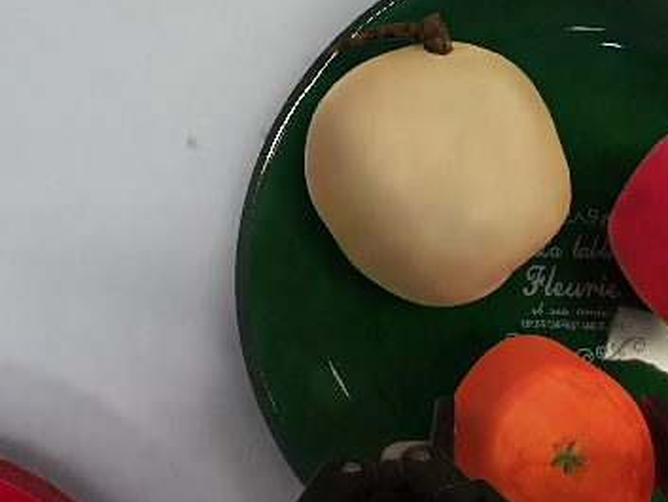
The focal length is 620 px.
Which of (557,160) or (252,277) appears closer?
(557,160)

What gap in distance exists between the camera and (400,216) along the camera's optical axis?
180 mm

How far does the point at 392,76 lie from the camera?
0.596ft

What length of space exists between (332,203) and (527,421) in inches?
3.34

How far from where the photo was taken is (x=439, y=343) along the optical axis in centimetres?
22.8

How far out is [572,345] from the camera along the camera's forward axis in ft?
0.714

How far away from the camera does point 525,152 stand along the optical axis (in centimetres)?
17.6

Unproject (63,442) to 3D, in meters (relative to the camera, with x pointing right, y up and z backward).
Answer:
(-0.103, -0.076, -0.254)

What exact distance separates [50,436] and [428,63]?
0.200 meters

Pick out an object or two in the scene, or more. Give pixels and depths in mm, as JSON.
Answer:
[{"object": "pale yellow fruit", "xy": [409, 169], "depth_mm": 176}]

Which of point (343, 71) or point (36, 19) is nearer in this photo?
point (343, 71)

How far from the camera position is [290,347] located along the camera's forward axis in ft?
0.730

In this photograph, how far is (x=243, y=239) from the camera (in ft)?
0.707

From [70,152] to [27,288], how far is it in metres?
0.056

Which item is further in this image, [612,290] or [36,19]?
[36,19]

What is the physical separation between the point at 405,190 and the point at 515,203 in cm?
3.2

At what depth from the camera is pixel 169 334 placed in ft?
0.825

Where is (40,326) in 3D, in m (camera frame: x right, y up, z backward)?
(-0.112, -0.031, -0.262)
